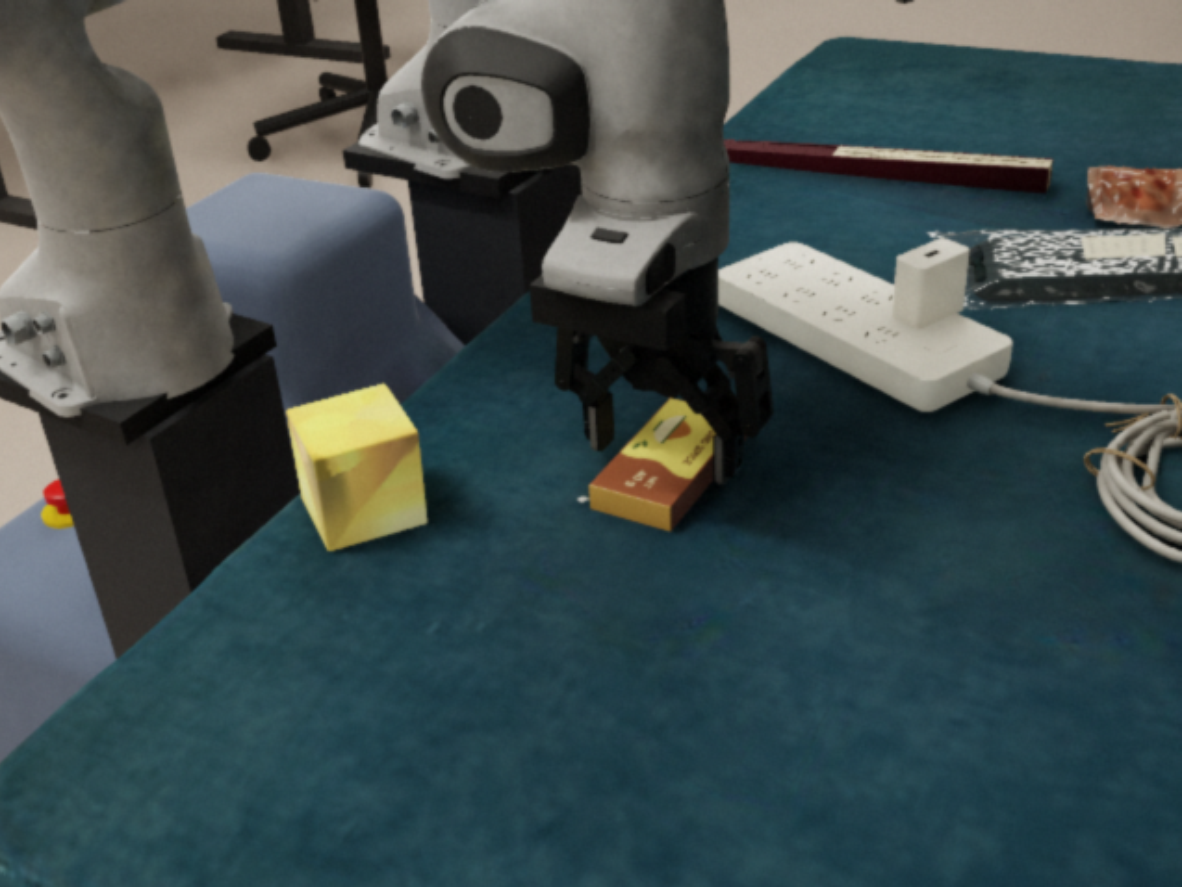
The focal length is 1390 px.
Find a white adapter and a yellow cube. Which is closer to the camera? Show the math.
White adapter: pixel (937, 297), depth ≈ 101.6 cm
Yellow cube: pixel (375, 435), depth ≈ 88.9 cm
Compare the depths: 88.9 < 101.6
Closer to the camera: yellow cube
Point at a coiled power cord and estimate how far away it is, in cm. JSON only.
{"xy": [1119, 472], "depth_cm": 86.5}
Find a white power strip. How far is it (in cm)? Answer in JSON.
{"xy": [850, 336], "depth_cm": 102.3}
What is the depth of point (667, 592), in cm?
84.6
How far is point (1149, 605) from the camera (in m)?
0.794
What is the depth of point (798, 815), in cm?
69.2
